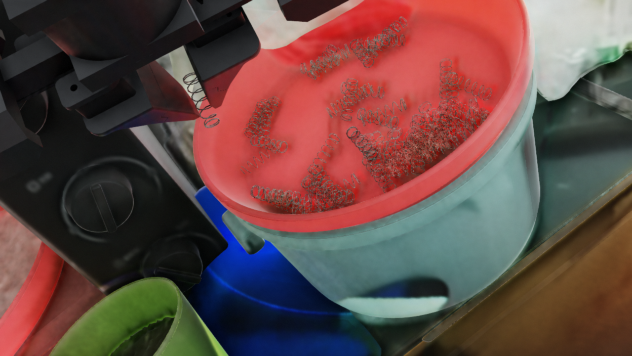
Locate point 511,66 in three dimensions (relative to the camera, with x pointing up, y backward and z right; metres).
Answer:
(0.068, -0.380, 0.119)

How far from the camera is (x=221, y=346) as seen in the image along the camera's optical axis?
17.42 inches

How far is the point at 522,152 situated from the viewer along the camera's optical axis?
14.55 inches

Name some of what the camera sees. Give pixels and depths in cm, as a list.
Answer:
- bucket (498, 219): 37.5 cm

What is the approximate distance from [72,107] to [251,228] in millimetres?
159

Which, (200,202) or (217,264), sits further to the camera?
(200,202)

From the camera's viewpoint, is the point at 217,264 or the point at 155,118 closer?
the point at 155,118

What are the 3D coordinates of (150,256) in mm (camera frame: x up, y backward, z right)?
(-54, -431, -114)

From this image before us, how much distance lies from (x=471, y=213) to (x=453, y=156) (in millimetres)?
54

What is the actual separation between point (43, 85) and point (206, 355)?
20.1 cm

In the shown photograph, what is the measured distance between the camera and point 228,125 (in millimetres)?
452

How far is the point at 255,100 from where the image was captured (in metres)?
0.47

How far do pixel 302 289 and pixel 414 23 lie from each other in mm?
211

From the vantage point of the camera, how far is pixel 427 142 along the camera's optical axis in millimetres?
354

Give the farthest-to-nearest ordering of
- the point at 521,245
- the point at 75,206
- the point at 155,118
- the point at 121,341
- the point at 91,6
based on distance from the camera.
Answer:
the point at 121,341 > the point at 521,245 > the point at 75,206 > the point at 155,118 > the point at 91,6

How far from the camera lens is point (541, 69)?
50.0 cm

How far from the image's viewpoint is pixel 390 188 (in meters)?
0.38

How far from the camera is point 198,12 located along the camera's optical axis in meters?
0.25
